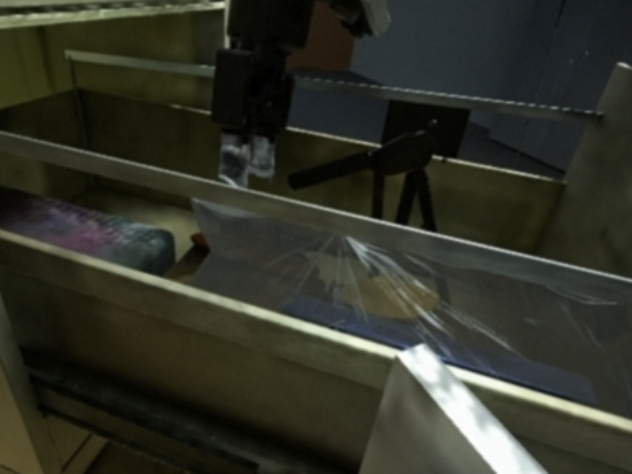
distance from the spot at pixel (123,149) to the small black tripod seen at (405,160) is roughly 456 millimetres
Of the spot at pixel (123,149) and the small black tripod seen at (405,160), the one in front from the camera's view is the small black tripod seen at (405,160).
From the look of it, the spot at pixel (466,217) is 516 millimetres from the camera.
The photo places the spot at pixel (22,139) at a depth of 222 millimetres.
